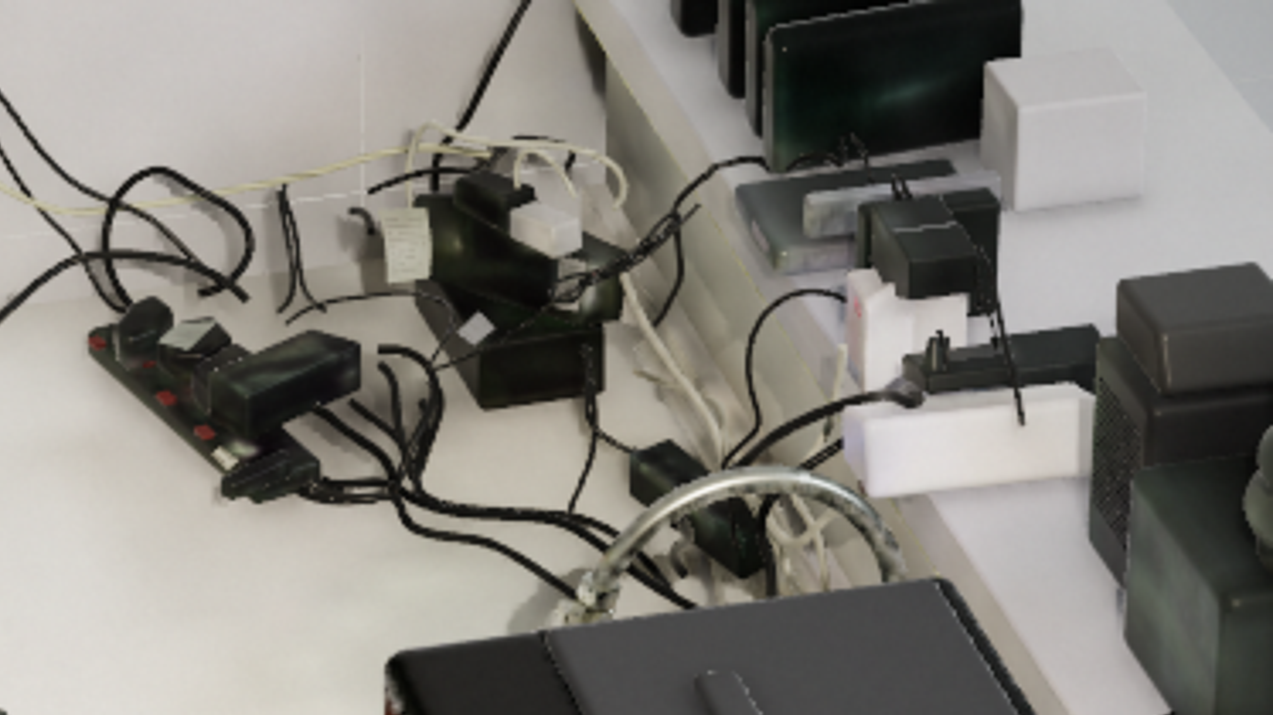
I'm about to grab the white box @ (1080,141). How wide is it (m)? Answer in a sentence. The width across the white box @ (1080,141) works out to 0.11 m.
How distant is the black power strip @ (151,366) from the white box @ (1080,141) (m)? Answer in a sentence. A straight line from the white box @ (1080,141) to the black power strip @ (151,366) would be 0.71 m long.
